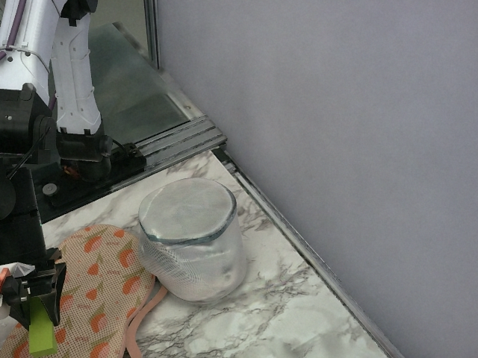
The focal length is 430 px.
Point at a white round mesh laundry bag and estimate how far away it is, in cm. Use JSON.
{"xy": [184, 240], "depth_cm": 63.9}
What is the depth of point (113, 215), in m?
0.826
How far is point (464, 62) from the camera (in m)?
0.448
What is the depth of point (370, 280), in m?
0.754
